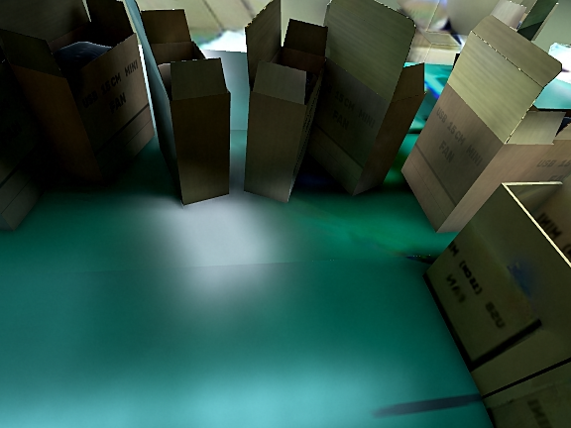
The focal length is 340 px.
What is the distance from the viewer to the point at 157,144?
77.6 cm

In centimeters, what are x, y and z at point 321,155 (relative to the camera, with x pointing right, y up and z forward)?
(8.5, 13.8, 79.0)

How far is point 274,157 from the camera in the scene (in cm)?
62.8

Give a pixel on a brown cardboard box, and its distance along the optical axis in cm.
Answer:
(466,130), 61.6 cm

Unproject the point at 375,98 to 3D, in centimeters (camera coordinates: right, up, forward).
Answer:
(15.9, 20.5, 60.1)

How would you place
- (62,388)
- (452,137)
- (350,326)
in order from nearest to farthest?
1. (62,388)
2. (350,326)
3. (452,137)

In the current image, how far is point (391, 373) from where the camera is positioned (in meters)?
0.507

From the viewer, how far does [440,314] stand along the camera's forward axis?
1.917 feet

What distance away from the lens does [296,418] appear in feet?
1.478

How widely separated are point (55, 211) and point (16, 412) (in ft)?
1.100

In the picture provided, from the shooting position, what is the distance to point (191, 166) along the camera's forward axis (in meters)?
0.604

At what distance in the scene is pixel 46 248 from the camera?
0.564 m

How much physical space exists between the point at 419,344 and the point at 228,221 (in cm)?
39.5

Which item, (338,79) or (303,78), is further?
(338,79)

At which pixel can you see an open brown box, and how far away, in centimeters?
(179, 88), 49.3 centimeters

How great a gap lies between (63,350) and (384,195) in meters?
0.652

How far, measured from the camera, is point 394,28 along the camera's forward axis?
1.690 ft

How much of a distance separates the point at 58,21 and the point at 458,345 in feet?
2.811

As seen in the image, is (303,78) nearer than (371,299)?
Yes
